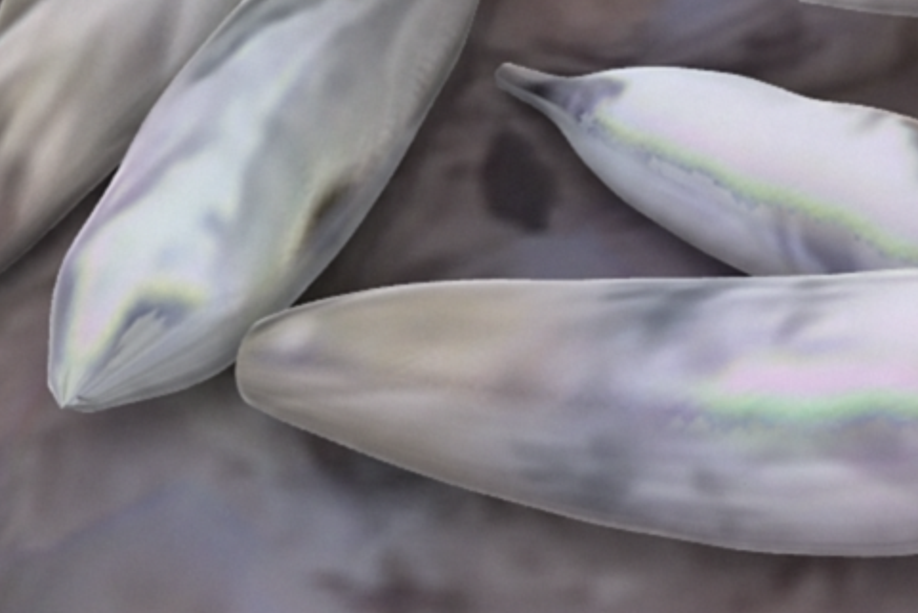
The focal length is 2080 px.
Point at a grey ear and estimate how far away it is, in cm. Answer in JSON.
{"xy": [682, 430], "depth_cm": 40.9}
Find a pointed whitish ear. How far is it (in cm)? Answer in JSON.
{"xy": [726, 136], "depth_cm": 48.5}
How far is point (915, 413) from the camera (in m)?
0.389
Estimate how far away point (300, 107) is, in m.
0.494
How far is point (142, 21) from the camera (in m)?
0.529
